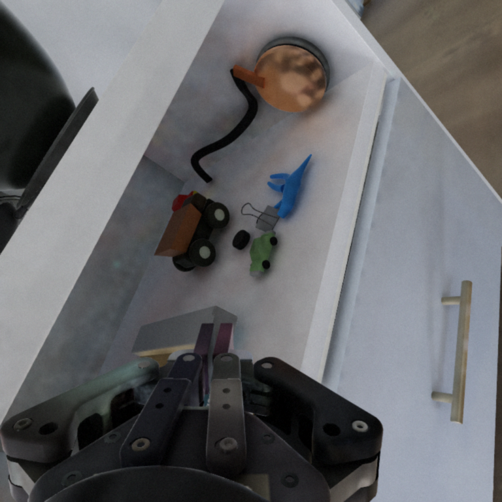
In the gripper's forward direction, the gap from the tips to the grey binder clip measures 0.199 m.
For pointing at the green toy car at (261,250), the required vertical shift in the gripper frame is up.
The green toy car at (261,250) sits 0.161 m from the gripper's fingertips.
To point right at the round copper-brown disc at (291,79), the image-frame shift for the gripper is up.
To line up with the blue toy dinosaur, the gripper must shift right.
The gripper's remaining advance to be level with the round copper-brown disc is 0.257 m.
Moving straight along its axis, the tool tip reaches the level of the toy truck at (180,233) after 0.244 m.
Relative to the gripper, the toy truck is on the left.
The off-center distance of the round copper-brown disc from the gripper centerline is 0.065 m right.
